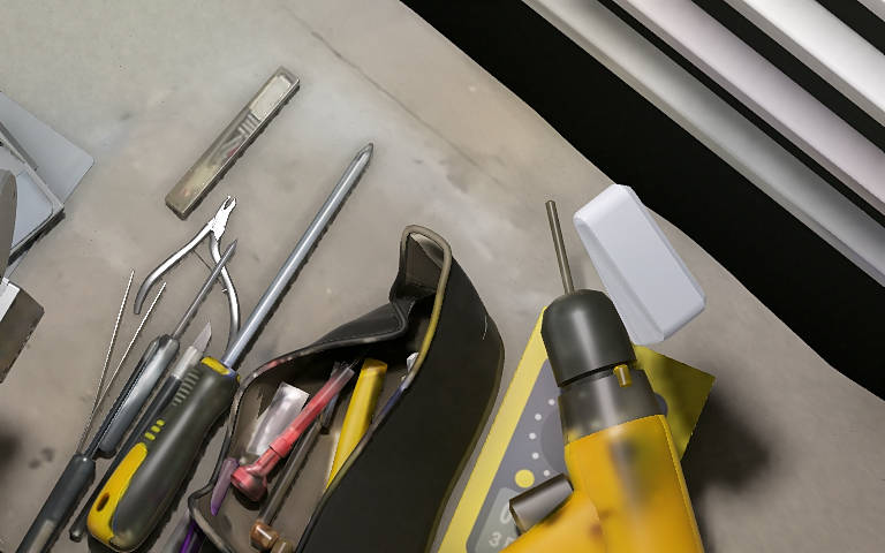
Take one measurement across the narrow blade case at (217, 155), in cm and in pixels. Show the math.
Physical size ≈ 9.7 cm
Endpoints: (173, 207), (291, 72)
Size in the image = √((291 − 173)² + (207 − 72)²) = 179 px
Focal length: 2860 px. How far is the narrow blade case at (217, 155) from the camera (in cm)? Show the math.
Depth = focal length × physical size / size in the image = 2860 × 9.7 / 179 = 155.0 cm
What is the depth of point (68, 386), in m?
1.542
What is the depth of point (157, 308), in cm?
154.8
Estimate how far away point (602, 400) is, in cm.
144.1
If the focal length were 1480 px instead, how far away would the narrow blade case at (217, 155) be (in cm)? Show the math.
Depth = focal length × physical size / size in the image = 1480 × 9.7 / 179 = 80.2 cm
